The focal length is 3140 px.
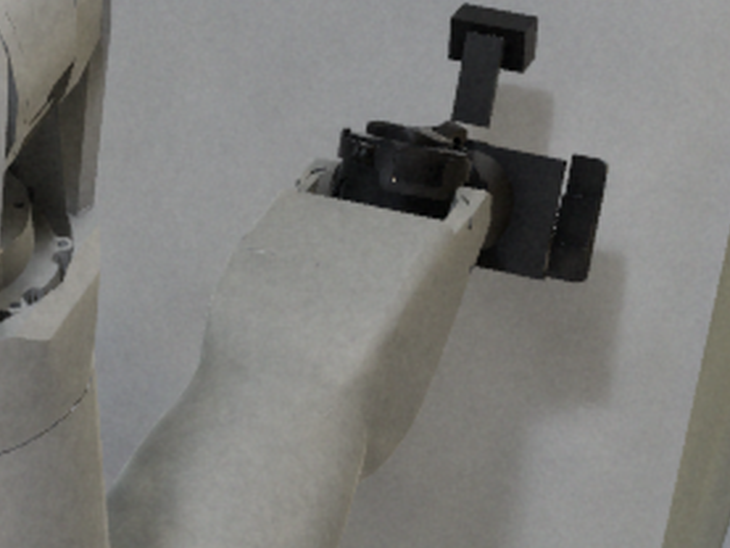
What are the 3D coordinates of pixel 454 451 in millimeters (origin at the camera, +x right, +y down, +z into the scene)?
(58, 115, 2036)

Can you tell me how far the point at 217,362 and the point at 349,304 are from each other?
0.067 metres

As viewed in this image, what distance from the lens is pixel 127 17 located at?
1.890 meters

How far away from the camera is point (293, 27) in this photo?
1.854 meters

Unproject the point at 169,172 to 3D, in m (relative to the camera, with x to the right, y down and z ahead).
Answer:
(-0.121, -0.063, 1.960)

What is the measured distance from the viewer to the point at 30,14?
956 millimetres

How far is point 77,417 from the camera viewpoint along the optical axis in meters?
1.056

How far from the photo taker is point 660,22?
176.5cm

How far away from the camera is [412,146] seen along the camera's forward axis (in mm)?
1536

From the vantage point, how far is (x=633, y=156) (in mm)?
1833

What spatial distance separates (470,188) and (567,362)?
422 millimetres

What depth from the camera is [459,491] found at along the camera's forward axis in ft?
6.752

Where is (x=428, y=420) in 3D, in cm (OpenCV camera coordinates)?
(4.1, 9.4, 202.6)

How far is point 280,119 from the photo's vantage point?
1.903 m
